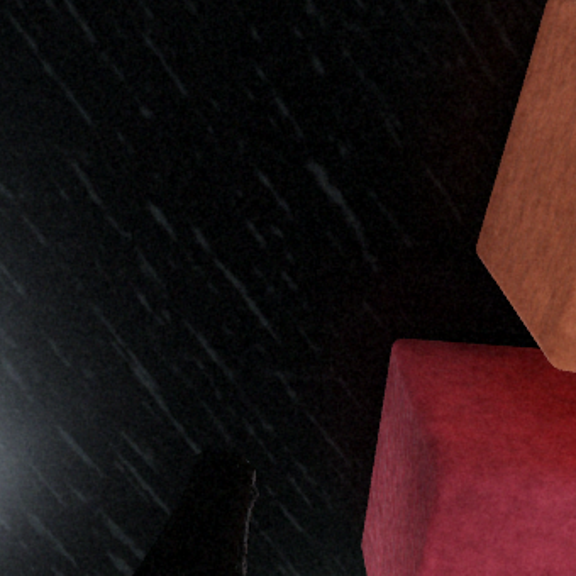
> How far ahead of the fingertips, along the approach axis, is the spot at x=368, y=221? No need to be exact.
approximately 1 inch
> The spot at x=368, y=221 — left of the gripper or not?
yes
